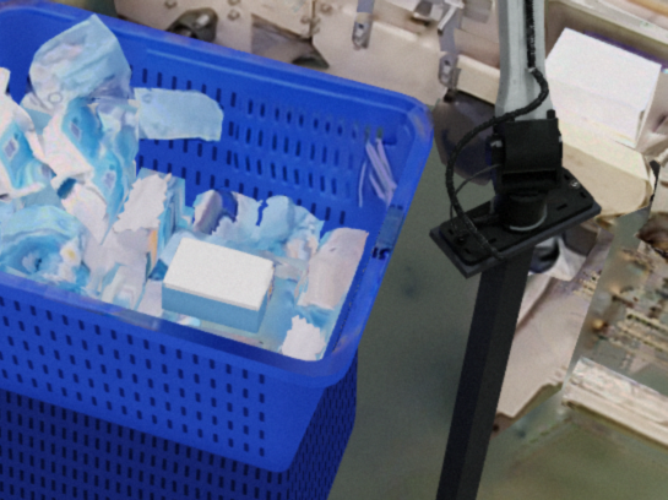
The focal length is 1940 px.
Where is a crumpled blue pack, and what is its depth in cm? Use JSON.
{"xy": [77, 251], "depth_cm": 273.0}
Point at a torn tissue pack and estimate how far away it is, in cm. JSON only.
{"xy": [3, 146], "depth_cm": 276.7}
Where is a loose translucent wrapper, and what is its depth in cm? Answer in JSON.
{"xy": [69, 59], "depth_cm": 279.6}
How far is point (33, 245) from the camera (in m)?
2.721
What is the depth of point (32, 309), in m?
2.578
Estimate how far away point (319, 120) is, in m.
2.806
